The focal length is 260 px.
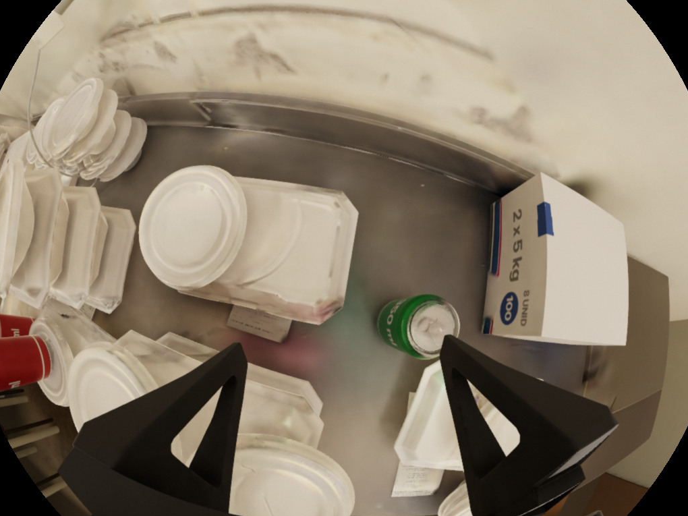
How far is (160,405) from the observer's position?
0.168 ft

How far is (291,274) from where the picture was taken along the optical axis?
274 mm

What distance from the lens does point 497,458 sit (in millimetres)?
67

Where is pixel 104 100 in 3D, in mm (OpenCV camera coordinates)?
(-370, -243, 233)

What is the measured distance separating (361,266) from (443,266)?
0.407ft

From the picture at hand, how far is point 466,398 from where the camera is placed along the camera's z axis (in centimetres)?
8.7

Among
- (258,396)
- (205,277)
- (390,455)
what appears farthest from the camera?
(390,455)

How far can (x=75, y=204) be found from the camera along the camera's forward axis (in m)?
0.196

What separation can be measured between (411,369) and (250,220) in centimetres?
28.6

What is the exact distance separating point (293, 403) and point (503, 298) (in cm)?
29.8

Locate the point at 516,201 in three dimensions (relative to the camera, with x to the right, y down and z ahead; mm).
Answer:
(254, -84, 326)

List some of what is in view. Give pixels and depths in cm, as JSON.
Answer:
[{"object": "white carton", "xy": [586, 303], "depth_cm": 24.0}, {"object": "white bowl", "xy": [79, 122], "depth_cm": 18.7}, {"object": "green can", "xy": [428, 323], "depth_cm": 23.3}]

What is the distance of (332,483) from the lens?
0.453ft

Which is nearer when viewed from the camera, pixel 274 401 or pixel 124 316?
pixel 274 401

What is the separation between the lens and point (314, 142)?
39.8cm

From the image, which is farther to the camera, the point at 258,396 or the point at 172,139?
the point at 172,139

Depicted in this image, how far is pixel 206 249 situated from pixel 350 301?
0.195 meters

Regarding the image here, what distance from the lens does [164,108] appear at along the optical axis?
13.60 inches
